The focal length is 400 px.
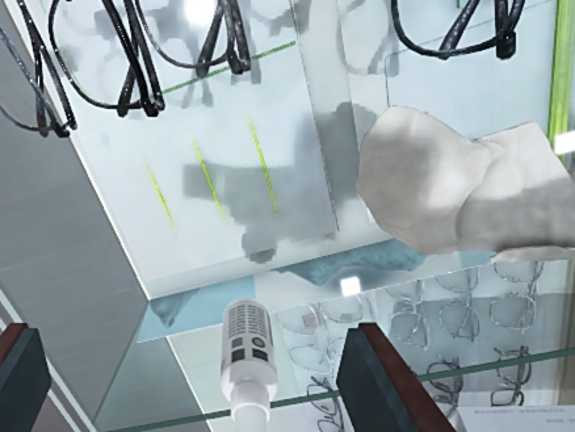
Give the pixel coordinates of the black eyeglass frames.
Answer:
[92,34]

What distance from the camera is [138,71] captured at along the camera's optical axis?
0.600ft

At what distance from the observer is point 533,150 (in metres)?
0.257

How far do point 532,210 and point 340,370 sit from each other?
0.208 meters

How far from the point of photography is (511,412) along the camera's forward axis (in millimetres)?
317

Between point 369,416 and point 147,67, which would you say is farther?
point 147,67

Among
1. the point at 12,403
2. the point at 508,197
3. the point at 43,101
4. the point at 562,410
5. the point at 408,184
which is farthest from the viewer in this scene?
the point at 562,410

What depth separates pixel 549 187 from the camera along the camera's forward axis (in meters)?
0.266

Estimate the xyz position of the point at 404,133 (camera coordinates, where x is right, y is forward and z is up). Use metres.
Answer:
(0.056, 0.235, 0.039)

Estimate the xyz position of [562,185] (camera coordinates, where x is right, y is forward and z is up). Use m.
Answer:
(0.146, 0.267, 0.012)

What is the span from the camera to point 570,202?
0.272 metres

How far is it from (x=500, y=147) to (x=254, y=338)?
0.167m

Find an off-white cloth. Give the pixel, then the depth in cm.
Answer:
[436,202], 23.9 cm

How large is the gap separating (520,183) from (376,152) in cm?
8.3

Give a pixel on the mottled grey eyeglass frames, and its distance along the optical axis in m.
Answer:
(191, 29), 0.192 m

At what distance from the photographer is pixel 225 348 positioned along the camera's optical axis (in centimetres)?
22.7

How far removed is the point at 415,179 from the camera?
23.6cm

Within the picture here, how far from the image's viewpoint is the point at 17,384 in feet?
0.238

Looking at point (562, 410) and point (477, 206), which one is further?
point (562, 410)

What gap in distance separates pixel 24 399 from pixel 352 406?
7.8cm
